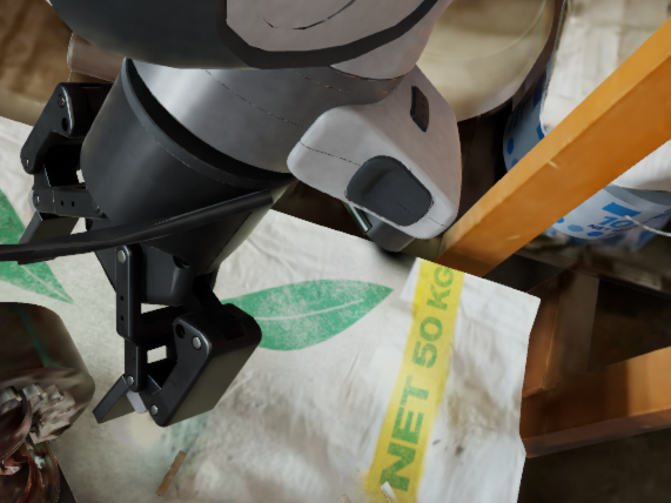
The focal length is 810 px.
Work out whether the spot at [394, 299] or the blue printed bucket at pixel [623, 205] is the more distant one. Reply in plain English. -> The blue printed bucket at pixel [623, 205] is further.
What's the depth to the spot at [84, 100], in metres? Reply in plain English. -> Around 0.349 m.
Guess how far the spot at [59, 46] is from the lens. (Unit: metres) Reply in plain English. -> It's 0.826 m away.
depth of the spot at [408, 118]
(Unit: metres) Reply in plain English. -> 0.280 m from the camera.
i need the depth for the spot at [182, 234]
(Unit: metres) Reply in plain English. -> Roughly 0.297 m from the viewpoint.
depth of the spot at [339, 461]
(Unit: metres) Reply in plain English. -> I'd say 0.659 m.
Is the gap between the camera and the spot at [173, 292] smaller than 0.1 m? -> No.
